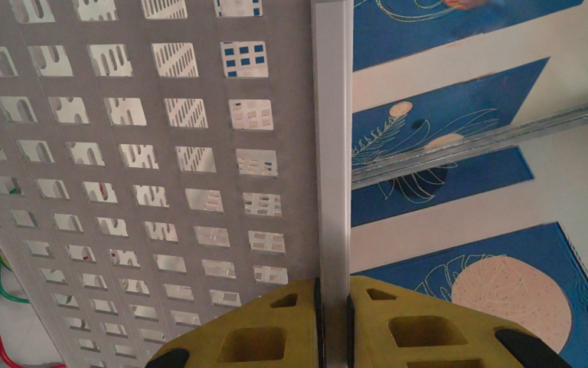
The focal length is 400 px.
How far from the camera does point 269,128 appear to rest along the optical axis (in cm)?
41.5

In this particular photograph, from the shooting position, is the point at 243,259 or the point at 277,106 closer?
the point at 277,106

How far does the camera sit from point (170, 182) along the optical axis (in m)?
0.090

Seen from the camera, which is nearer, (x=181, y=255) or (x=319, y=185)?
(x=319, y=185)

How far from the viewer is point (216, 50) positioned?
7.2 cm

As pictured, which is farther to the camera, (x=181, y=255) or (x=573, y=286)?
(x=573, y=286)

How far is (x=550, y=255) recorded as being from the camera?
0.899 meters

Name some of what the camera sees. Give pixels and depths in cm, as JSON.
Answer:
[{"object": "white basket", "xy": [300, 88], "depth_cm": 7.2}]

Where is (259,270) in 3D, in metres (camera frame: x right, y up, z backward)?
(-0.024, -0.058, -0.269)

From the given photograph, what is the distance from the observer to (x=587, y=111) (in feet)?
3.226

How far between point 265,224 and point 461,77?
794 mm

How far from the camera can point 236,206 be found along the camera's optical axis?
89mm

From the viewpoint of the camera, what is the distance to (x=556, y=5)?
0.660 m

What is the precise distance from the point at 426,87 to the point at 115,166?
2.542ft

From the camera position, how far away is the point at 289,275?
97 millimetres

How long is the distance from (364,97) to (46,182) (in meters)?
0.680

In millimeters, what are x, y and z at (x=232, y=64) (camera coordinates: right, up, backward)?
(-95, 185, -612)

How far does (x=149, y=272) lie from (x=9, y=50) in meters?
0.061
